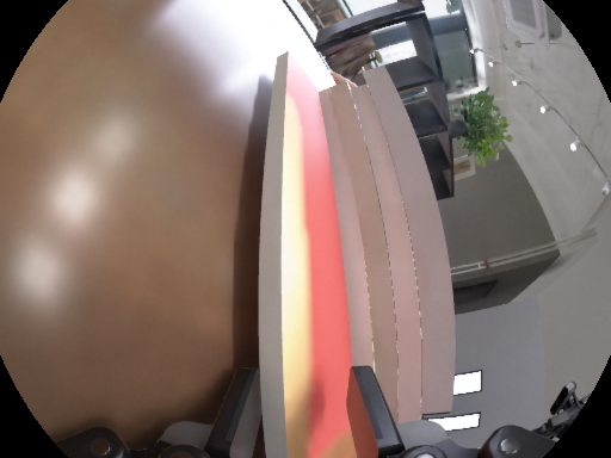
Q1. pointing at the book at (x=409, y=391): required horizontal and vertical move
A rough figure will do.
A1. 2 in right and 1 in down

Q2. pointing at the red book at (x=298, y=199): required horizontal and vertical move
A rough figure will do.
A2. 0 in left and 3 in up

Q3. pointing at the thin book at (x=362, y=171): required horizontal and vertical move
A rough figure will do.
A3. 1 in right and 3 in up

